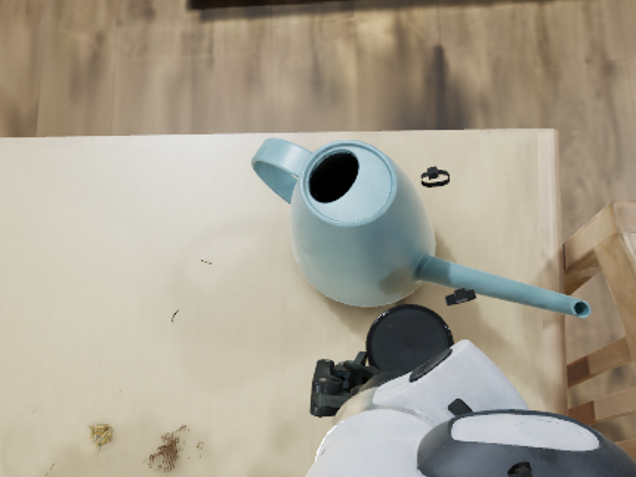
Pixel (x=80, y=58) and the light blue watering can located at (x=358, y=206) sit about 1.3 meters from each other.
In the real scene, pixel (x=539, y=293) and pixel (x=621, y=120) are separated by 1.1 meters, point to point.
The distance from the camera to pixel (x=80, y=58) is 1.8 meters.
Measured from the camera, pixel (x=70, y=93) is 1.8 meters away.
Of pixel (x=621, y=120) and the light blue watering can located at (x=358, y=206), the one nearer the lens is the light blue watering can located at (x=358, y=206).
